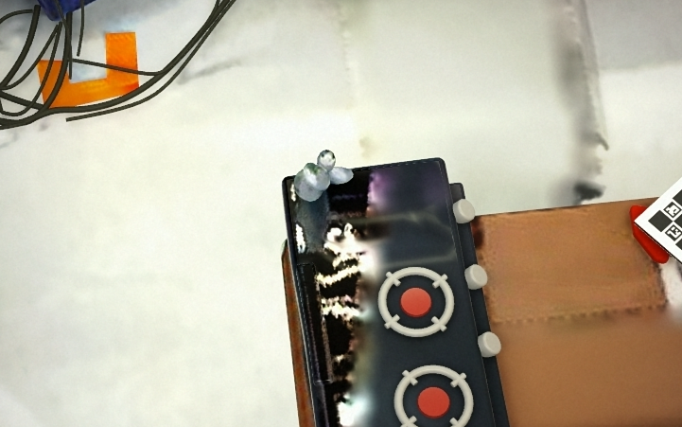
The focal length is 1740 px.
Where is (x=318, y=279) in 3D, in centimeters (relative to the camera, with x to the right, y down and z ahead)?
(-2.4, 7.1, 186.3)

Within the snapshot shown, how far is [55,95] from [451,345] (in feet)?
3.84

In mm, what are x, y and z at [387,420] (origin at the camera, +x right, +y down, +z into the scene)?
(48, 213, 1788)

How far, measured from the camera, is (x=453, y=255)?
1876 millimetres

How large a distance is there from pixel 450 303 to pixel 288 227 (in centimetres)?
19.9

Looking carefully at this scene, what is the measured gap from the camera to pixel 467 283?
1.87 meters

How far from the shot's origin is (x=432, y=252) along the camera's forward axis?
6.160ft

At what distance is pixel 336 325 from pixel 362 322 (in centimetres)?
2.8

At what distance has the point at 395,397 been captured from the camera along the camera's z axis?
70.64 inches

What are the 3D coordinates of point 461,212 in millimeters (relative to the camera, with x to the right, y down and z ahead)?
(131, -1, 1898)

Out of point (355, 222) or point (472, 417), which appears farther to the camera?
point (355, 222)

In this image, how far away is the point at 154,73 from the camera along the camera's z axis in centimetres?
280.5

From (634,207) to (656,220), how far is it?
0.04m

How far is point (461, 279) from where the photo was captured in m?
1.86

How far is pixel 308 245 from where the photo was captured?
1882 millimetres

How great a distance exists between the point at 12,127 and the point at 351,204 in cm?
100.2

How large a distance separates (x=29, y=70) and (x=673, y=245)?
1.29 metres

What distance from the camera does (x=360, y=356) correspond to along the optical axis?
5.976ft

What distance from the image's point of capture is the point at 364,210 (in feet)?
6.29
